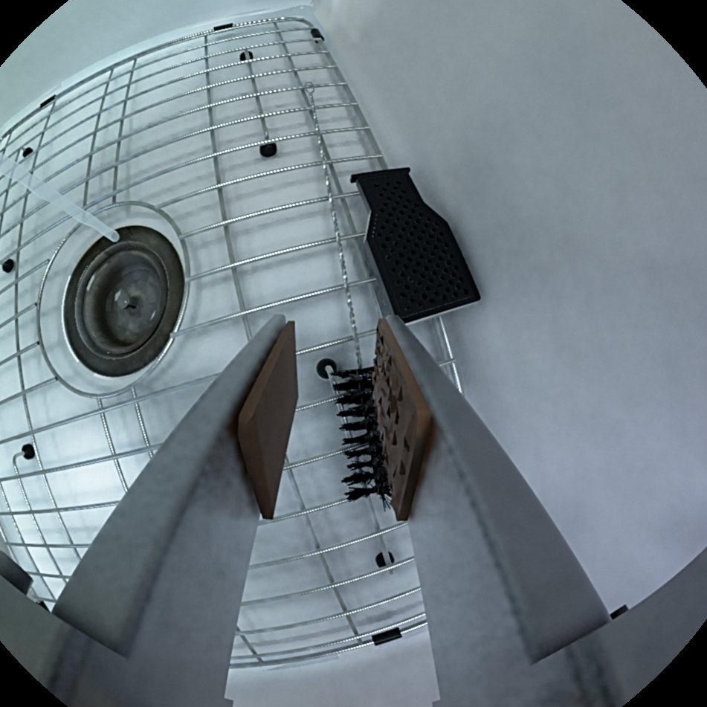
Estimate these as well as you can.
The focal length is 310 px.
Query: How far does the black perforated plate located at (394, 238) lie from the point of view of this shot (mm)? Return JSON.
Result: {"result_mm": 157}
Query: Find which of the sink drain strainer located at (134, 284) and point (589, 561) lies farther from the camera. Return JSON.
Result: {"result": "sink drain strainer located at (134, 284)"}
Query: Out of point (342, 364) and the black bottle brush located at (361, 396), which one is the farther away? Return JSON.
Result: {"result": "point (342, 364)"}
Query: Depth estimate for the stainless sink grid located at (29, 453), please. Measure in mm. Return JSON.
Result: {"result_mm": 130}
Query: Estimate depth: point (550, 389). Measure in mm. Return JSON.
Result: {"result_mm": 125}
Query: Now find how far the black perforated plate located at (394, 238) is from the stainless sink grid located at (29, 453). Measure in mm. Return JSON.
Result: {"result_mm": 298}
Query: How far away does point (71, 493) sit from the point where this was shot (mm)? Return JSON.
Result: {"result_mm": 143}
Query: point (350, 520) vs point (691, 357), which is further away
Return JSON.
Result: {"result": "point (350, 520)"}
